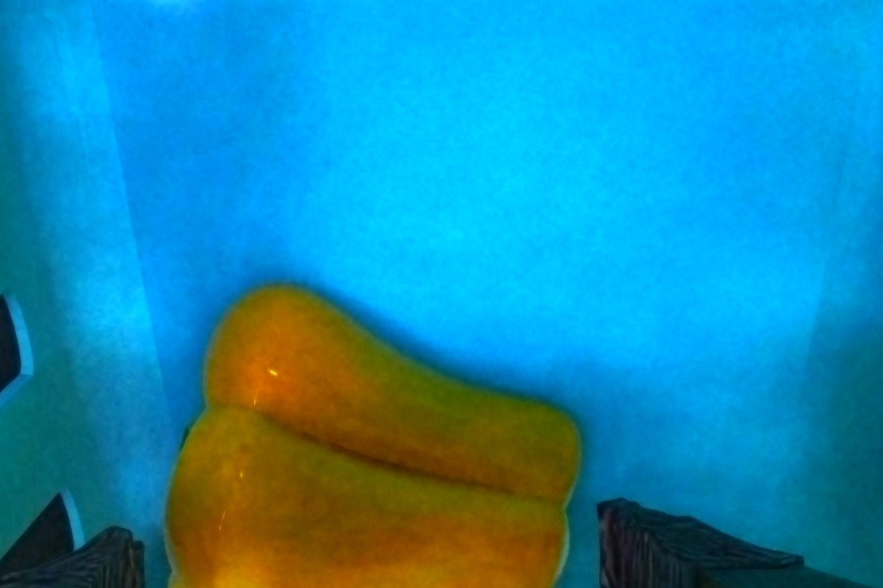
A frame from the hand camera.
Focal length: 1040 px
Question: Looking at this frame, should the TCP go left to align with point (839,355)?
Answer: no

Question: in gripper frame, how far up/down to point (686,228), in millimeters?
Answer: Go 40 mm up.

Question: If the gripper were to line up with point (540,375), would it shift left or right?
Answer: Pretty sure it's right.

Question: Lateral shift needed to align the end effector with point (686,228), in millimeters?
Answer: Maybe 44 mm right.

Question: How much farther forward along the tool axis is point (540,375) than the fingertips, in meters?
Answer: 0.017 m in the pointing direction.

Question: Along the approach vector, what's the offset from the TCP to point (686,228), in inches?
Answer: About 0.6 in, forward only.

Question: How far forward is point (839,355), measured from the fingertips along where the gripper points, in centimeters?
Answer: 1.1 cm more.

